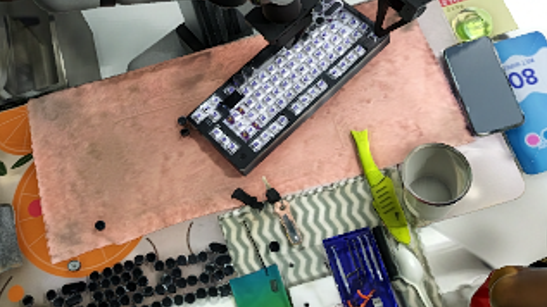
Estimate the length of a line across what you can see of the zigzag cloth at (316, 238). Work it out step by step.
True span ≈ 20.2 cm
Endpoints: (253, 272), (374, 209)
Apparent span = √((374 − 253)² + (272 − 209)²) = 136 px
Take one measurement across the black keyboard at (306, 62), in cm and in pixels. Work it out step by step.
True span ≈ 33.8 cm
Endpoints: (214, 148), (360, 12)
Apparent span = √((360 − 214)² + (148 − 12)²) = 200 px
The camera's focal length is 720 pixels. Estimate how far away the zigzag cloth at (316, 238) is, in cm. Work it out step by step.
Depth = focal length × true span ÷ apparent span = 720 × 20.2 ÷ 136 = 106.9 cm
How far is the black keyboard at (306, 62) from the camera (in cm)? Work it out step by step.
Depth = focal length × true span ÷ apparent span = 720 × 33.8 ÷ 200 = 121.7 cm
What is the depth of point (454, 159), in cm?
100.7
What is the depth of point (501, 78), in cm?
111.7
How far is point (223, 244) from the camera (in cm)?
108.8
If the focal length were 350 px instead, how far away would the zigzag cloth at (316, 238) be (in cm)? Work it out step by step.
Depth = focal length × true span ÷ apparent span = 350 × 20.2 ÷ 136 = 52.0 cm
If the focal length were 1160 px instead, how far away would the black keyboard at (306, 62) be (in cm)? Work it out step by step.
Depth = focal length × true span ÷ apparent span = 1160 × 33.8 ÷ 200 = 196.0 cm
